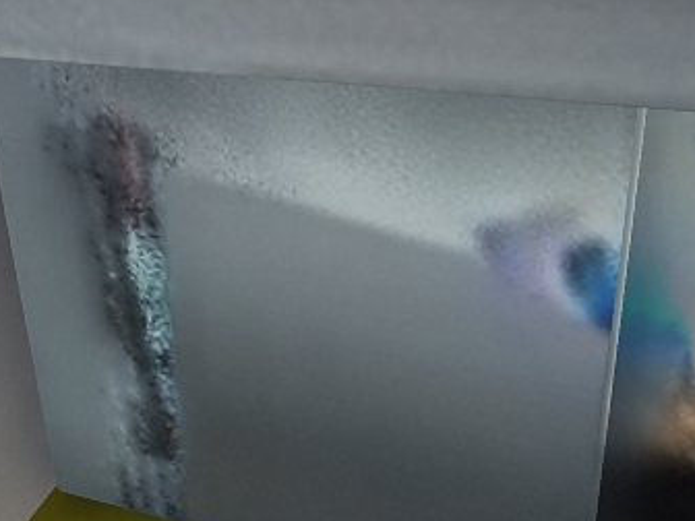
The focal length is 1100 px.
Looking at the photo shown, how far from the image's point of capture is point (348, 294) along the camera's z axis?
0.732ft

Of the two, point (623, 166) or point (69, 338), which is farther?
point (69, 338)

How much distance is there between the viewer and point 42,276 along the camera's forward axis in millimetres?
251

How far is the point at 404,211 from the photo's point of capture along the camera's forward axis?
211 mm

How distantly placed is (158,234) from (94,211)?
0.016m

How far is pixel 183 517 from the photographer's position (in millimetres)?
269

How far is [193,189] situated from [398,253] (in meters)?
0.045

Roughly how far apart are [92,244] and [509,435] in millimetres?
99

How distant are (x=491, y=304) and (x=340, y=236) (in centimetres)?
3.2

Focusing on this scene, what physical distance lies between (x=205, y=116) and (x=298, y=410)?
0.068 meters

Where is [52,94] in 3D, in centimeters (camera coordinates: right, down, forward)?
(-6.1, -3.5, 22.7)

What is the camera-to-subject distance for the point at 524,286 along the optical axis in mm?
208

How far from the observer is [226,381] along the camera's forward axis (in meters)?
0.245

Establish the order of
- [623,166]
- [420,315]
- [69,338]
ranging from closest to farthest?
[623,166], [420,315], [69,338]

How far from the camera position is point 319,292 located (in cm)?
22.5

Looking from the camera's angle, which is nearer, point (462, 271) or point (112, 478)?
point (462, 271)

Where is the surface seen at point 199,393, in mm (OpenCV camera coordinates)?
(-34, 31, 249)

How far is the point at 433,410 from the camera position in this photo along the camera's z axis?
0.228 m

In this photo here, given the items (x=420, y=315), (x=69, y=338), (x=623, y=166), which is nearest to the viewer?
(x=623, y=166)

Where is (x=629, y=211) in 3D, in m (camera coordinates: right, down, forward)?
(0.049, -0.008, 0.198)

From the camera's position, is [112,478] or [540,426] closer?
[540,426]

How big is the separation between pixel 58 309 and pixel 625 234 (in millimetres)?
129

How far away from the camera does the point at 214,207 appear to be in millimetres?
225
